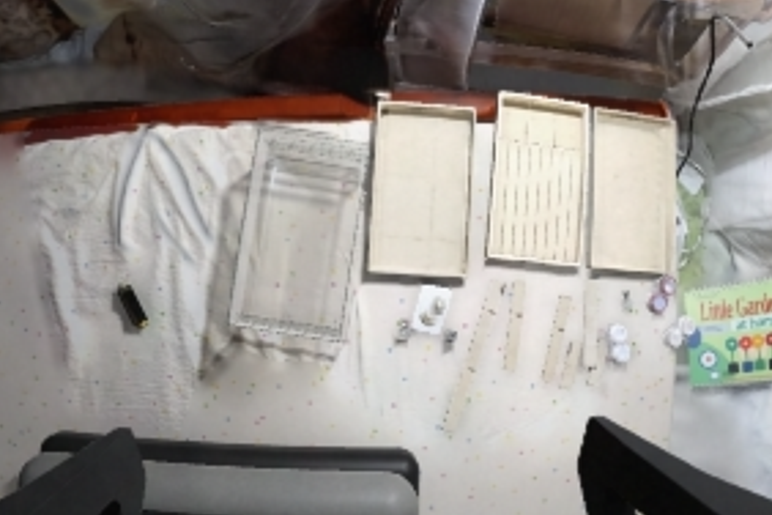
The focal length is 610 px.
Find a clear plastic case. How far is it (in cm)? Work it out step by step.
Pixel: (310, 264)
Edge pixels: (282, 333), (313, 134)
Apparent size = √((313 − 282)² + (333 − 134)²) = 201 px
Real size ≈ 24.1 cm
Depth = focal length × real size ÷ apparent size = 610 × 24.1 ÷ 201 = 73.1 cm
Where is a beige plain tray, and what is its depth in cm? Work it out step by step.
Pixel: (436, 215)
Edge pixels: (418, 276), (428, 104)
Apparent size = √((428 − 418)² + (276 − 104)²) = 172 px
Real size ≈ 23.0 cm
Depth = focal length × real size ÷ apparent size = 610 × 23.0 ÷ 172 = 81.6 cm
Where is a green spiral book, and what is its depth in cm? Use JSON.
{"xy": [762, 349], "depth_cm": 82.0}
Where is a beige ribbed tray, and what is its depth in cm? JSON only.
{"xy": [551, 223], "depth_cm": 78.9}
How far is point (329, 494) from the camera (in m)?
0.602
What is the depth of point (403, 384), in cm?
79.4
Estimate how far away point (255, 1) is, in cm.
81.6
